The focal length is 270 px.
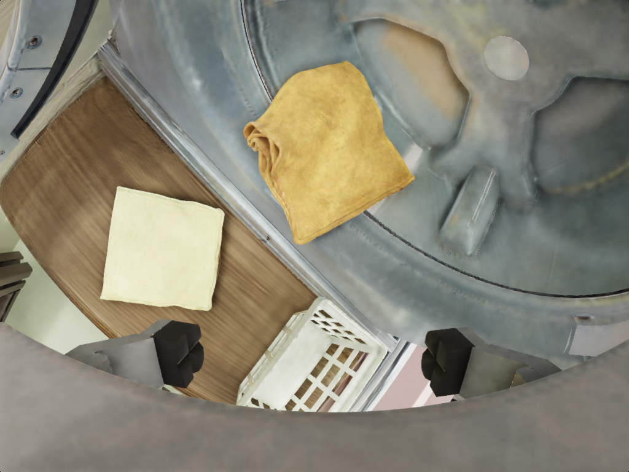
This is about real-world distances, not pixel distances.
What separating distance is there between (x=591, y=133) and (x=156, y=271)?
1.111 feet

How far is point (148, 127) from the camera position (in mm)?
205

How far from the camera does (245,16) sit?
101 millimetres

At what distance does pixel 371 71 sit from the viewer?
18.0cm

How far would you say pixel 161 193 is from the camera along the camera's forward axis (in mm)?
214

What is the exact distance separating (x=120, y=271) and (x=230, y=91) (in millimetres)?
171

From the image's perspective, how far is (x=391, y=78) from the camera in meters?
0.176

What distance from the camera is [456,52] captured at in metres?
0.115

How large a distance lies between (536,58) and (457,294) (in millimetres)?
152

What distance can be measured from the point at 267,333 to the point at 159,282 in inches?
4.68

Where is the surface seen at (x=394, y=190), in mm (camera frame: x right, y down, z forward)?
(53, -31, 174)

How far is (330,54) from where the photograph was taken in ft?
0.516

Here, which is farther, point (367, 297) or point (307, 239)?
point (367, 297)

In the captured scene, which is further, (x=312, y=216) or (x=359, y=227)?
(x=359, y=227)

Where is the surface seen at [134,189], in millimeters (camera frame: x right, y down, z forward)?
(-158, -41, 198)

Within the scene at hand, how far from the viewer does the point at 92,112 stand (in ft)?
0.575

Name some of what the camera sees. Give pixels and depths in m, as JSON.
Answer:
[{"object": "yellow cloth", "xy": [182, 257], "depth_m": 0.216}, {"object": "white plastic basket", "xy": [299, 359], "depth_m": 0.277}, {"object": "orange cloth", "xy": [327, 130], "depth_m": 0.151}]

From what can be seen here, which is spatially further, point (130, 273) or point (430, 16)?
point (130, 273)
